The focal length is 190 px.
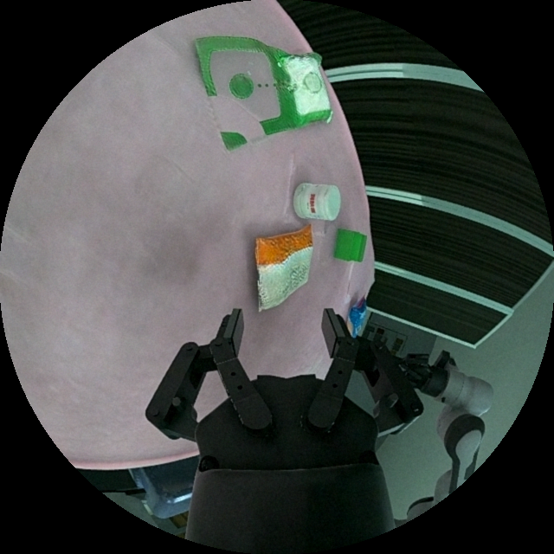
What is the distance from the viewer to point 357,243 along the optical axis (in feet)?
1.219

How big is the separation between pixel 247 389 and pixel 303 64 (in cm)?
34.5

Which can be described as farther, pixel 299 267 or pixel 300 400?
pixel 299 267

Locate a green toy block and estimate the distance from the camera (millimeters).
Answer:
[346, 251], 388 millimeters

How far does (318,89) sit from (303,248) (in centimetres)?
24.2

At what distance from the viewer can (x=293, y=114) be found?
191 mm

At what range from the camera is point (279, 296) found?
23.0cm

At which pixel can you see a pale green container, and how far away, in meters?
(304, 196), 0.239 meters

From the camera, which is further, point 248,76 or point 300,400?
point 248,76

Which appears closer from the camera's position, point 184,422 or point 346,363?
point 184,422

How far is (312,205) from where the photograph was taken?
0.235 metres

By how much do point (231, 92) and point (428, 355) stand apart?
0.573 m

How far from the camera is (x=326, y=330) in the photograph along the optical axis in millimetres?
141

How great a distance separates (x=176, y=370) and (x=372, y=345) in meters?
0.118

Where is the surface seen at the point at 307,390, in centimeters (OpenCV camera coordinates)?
(1.5, 5.6, 8.2)

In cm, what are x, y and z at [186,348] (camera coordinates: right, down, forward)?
(-5.5, 4.3, 10.2)

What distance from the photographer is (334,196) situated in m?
0.235

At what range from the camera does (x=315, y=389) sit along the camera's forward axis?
82mm

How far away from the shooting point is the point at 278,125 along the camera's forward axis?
0.186 meters
